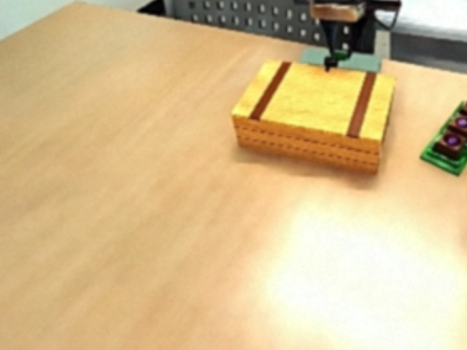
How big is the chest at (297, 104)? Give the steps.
Physical size ≈ 20.2 cm
Opposite edges: (245, 93), (387, 123)
Size in pixels = √((387 - 245)² + (123 - 93)²) = 145 px
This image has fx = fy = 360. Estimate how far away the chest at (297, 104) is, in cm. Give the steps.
Depth = focal length · physical size / size in pixels = 360 · 20.2 / 145 = 50.2 cm
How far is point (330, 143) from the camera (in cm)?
47.0
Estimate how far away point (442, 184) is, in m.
0.465
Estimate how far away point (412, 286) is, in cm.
37.6
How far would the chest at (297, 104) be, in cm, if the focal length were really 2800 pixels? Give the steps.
Depth = focal length · physical size / size in pixels = 2800 · 20.2 / 145 = 390.1 cm
